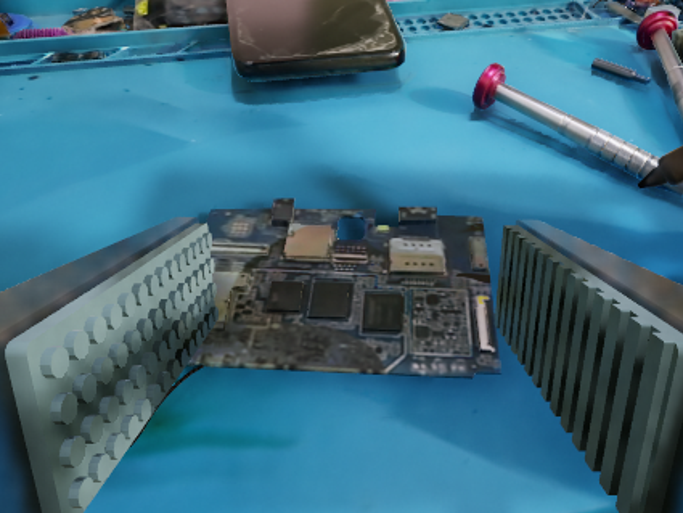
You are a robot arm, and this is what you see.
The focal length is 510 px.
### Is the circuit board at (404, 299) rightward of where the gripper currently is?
Yep

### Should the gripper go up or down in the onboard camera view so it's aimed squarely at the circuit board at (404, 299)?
Down

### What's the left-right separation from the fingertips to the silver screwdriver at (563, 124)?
Right by 7.9 cm

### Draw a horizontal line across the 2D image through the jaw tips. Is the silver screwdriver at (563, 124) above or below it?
Above

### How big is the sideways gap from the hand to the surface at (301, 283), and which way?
Left by 1.7 cm

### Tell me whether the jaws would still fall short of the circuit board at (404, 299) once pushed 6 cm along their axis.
Nope

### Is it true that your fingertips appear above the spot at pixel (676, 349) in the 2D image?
Yep

